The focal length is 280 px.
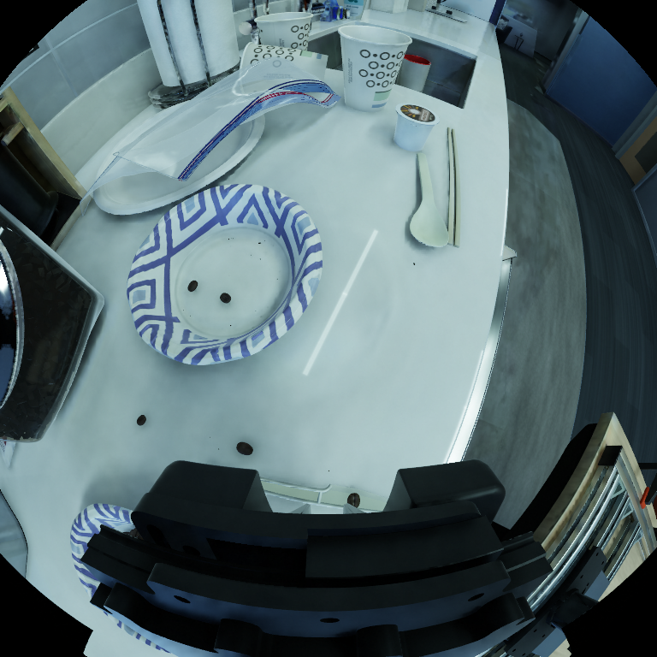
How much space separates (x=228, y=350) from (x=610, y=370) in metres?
2.042

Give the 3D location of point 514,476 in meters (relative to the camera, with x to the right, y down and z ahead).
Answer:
(0.828, 0.661, 0.936)

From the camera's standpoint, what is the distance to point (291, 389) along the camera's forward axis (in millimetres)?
193

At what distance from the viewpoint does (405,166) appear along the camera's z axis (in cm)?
26.5

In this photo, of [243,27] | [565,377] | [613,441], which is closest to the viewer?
[613,441]

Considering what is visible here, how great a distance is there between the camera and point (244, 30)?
1.052 ft

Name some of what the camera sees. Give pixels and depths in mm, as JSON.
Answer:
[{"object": "white coffee pod", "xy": [414, 137], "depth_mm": 252}, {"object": "paper cup", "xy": [372, 65], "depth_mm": 220}, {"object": "nearly empty bowl", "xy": [261, 235], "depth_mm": 227}, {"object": "clear zip bag", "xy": [230, 109], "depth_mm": 182}]

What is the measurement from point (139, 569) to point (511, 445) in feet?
4.442

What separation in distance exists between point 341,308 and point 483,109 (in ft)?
1.550

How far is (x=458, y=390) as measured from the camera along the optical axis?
197 millimetres

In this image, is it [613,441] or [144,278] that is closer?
[144,278]

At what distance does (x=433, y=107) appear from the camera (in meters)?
0.318

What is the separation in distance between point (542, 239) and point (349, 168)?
1.732 meters

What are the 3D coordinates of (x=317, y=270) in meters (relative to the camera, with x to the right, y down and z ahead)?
(-0.007, -0.038, 0.181)

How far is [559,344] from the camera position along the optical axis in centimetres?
112.8

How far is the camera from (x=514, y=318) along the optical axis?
115.6 cm

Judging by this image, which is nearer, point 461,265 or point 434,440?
point 434,440

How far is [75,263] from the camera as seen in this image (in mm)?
219
